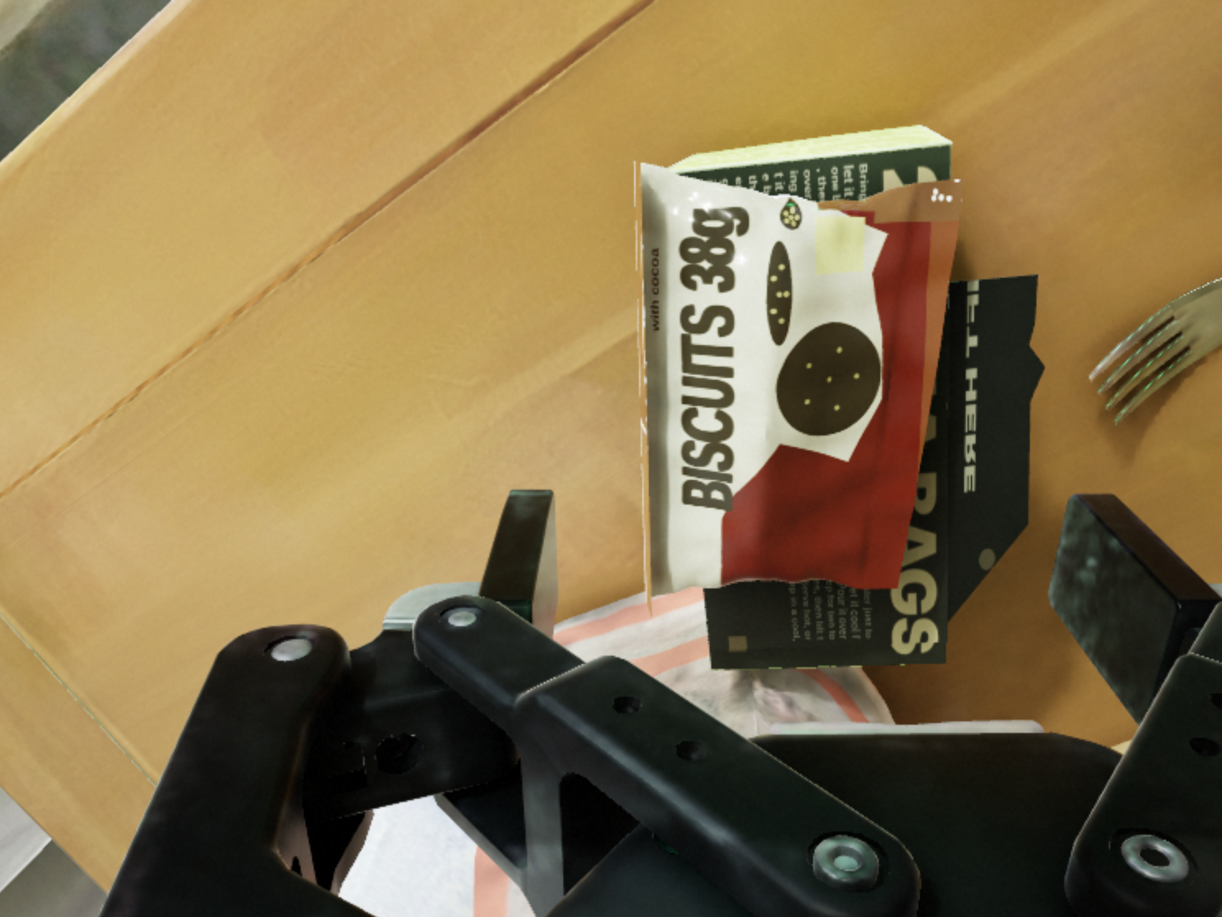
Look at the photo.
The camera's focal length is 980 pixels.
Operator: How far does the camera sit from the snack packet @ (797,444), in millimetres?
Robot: 220 mm
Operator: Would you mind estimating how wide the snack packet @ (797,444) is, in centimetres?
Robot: 6.8 cm
